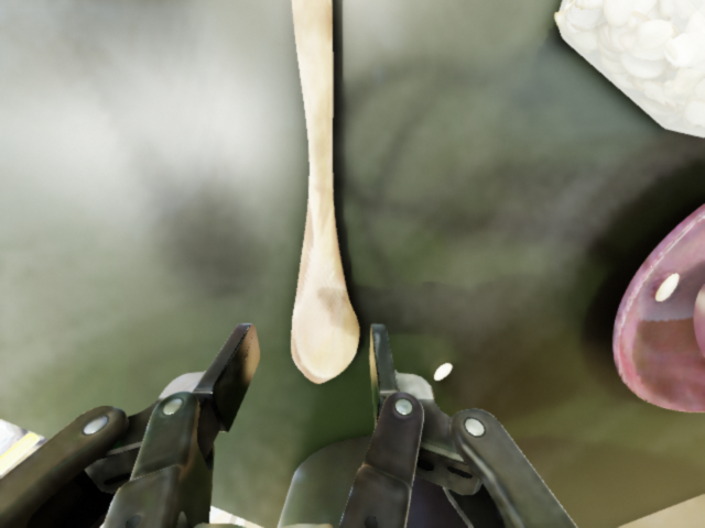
> left or right of the gripper, point (611,424)?
Right
> which direction should the robot hand go, and how much, to face point (539,146) straight on
Right by 120 mm; up by 83 mm
> How far do the fingertips need to slide left or right to match up with the light brown wooden spoon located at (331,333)?
Right by 4 mm
> Left or right of the gripper: point (586,331)?
Right
> Up or down, going by the wrist camera, to point the end effector at point (611,424)?
Down
> For this image, determine the depth of the light brown wooden spoon.
186 mm
